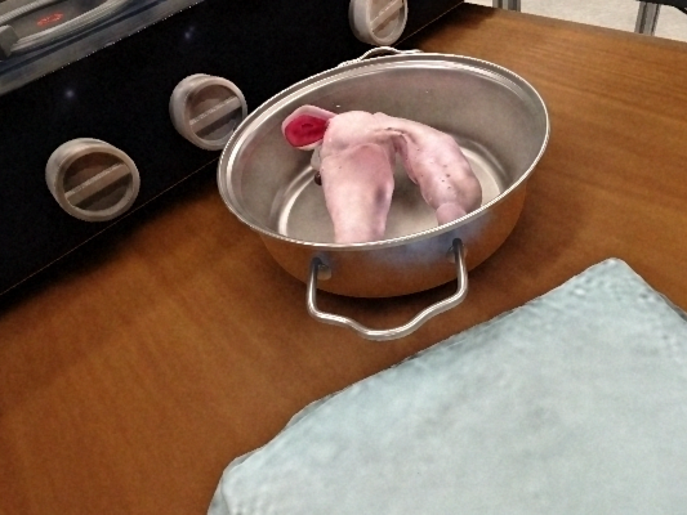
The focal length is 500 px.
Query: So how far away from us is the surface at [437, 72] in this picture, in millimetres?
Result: approximately 181 millimetres
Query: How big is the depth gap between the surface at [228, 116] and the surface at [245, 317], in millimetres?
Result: approximately 33 millimetres
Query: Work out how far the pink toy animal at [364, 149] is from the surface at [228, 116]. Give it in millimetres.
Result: approximately 65 millimetres
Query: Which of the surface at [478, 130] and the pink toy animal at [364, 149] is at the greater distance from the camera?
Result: the surface at [478, 130]
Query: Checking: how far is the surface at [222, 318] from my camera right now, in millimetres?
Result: approximately 157 millimetres
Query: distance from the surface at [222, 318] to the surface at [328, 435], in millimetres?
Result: approximately 60 millimetres
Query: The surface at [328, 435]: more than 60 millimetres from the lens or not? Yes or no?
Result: yes
